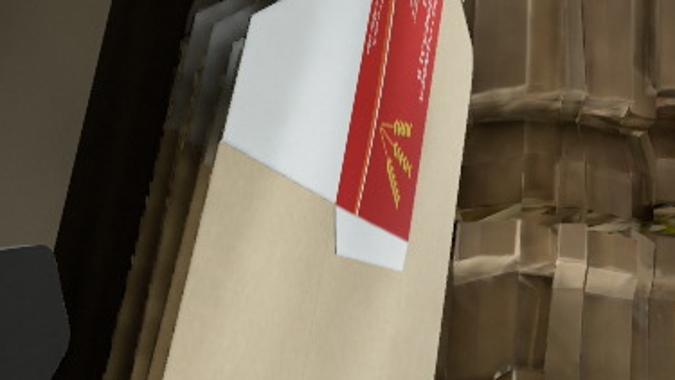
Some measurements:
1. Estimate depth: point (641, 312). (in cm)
38.0
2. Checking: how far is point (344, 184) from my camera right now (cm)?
15.8
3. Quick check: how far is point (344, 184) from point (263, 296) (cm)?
4.6
